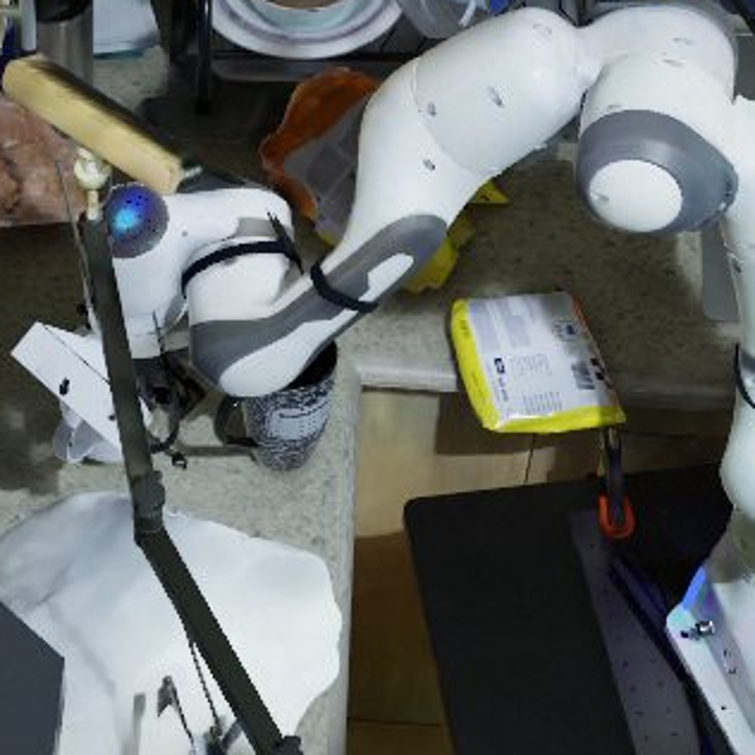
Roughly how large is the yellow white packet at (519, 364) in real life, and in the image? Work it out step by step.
Actual size ≈ 13.5 cm
Edges: (461, 373), (599, 353)
Size in pixels = √((599 - 461)² + (373 - 353)²) = 139 px
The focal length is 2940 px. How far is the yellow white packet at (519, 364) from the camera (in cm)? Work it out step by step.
Depth = focal length × actual size / size in pixels = 2940 × 13.5 / 139 = 285.5 cm
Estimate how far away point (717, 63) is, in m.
2.200
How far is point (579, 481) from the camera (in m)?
2.781
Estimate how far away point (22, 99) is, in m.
2.218
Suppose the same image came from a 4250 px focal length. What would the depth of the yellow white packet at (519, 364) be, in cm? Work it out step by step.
Depth = focal length × actual size / size in pixels = 4250 × 13.5 / 139 = 412.8 cm
